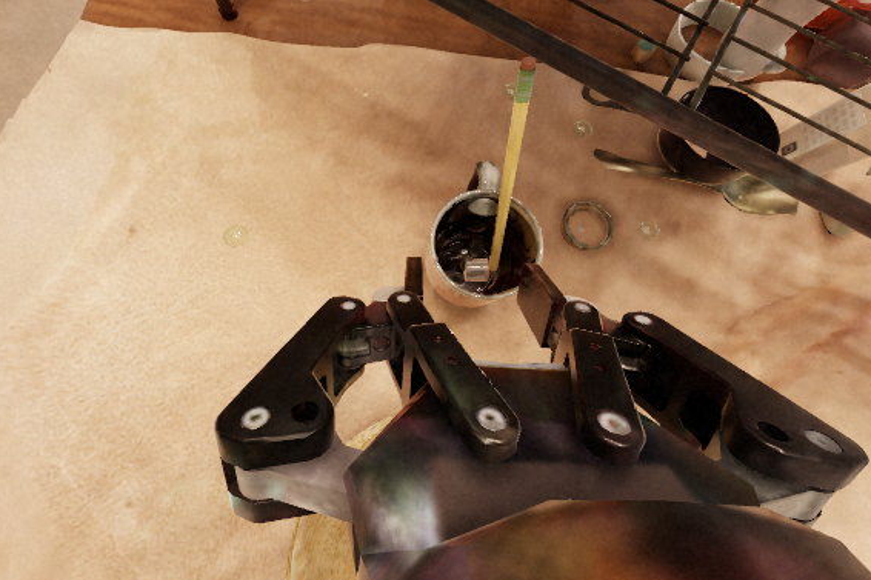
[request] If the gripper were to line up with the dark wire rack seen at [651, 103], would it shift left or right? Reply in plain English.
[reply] The dark wire rack seen at [651, 103] lies to the gripper's right.
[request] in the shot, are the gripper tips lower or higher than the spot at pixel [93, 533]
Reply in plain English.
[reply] The gripper tips are higher in the shot.
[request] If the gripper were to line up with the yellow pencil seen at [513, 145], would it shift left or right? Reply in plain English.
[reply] The yellow pencil seen at [513, 145] lies to the gripper's right.
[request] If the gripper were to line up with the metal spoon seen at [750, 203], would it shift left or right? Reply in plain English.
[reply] The metal spoon seen at [750, 203] lies to the gripper's right.
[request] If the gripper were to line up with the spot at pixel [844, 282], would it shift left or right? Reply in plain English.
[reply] The spot at pixel [844, 282] lies to the gripper's right.
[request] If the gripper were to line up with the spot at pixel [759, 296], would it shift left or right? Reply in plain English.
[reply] The spot at pixel [759, 296] lies to the gripper's right.
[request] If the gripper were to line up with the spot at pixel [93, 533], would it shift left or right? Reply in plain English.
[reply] The spot at pixel [93, 533] lies to the gripper's left.
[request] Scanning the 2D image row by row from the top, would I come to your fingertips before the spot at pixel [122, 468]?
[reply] Yes.
